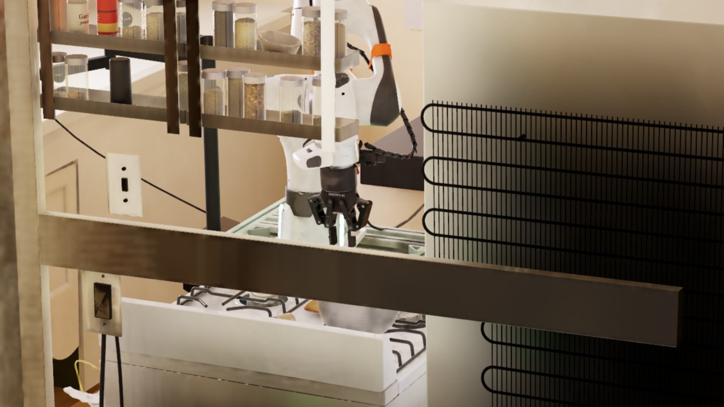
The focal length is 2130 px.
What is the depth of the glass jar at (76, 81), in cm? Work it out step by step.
Actual size ~ 6.2 cm
Edges: (76, 65), (77, 98)
Size in the image = sqrt((77 - 76)**2 + (98 - 65)**2) = 33 px
Distance = focal length * actual size / size in the image = 2130 * 6.2 / 33 = 400.2 cm
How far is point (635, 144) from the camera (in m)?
3.547
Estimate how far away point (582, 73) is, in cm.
355.2
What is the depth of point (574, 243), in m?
3.614
